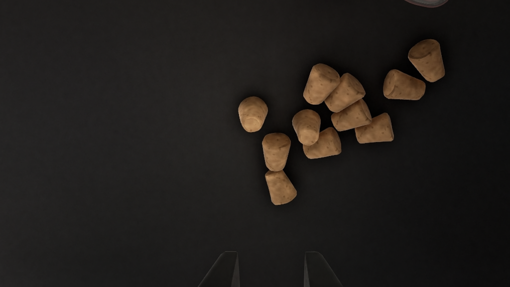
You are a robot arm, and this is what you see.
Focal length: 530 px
the tan cork at column 251, row 116 up/down offset (gripper frame) (cm): 1.5 up
approach-axis distance from the jaw tips to the loose cork at column 280, row 193 (cm): 4.2
pre-approach TCP alignment for the spot at column 310, row 50 (cm): 0.9 to the right, 3.0 up
the spot at column 5, row 244 left-right relation to gripper: left
